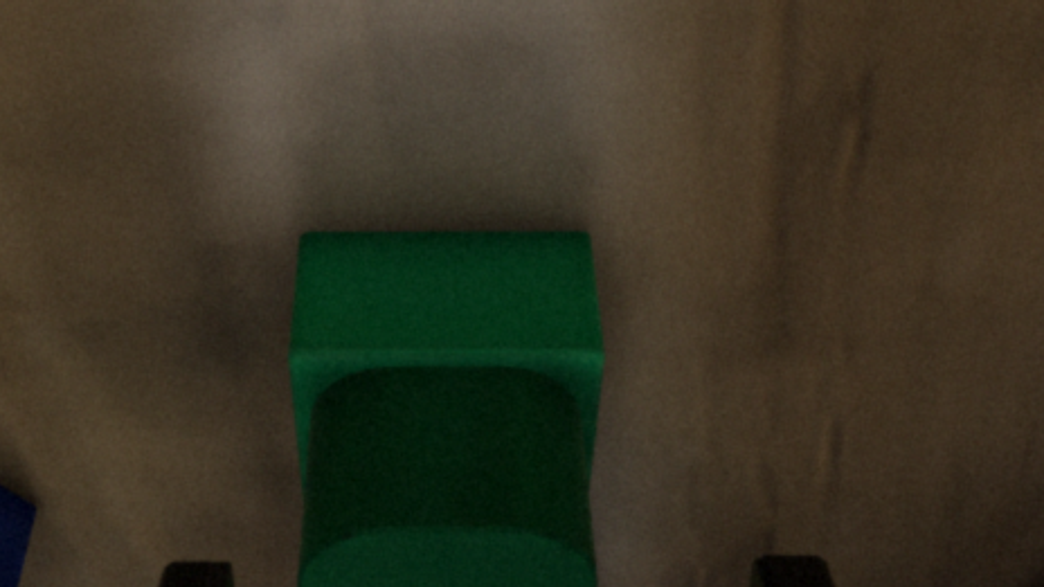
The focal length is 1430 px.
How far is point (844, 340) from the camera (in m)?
0.165
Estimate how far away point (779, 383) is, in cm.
17.0
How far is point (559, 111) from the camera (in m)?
0.142
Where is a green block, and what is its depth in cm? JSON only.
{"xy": [482, 392], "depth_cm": 13.8}
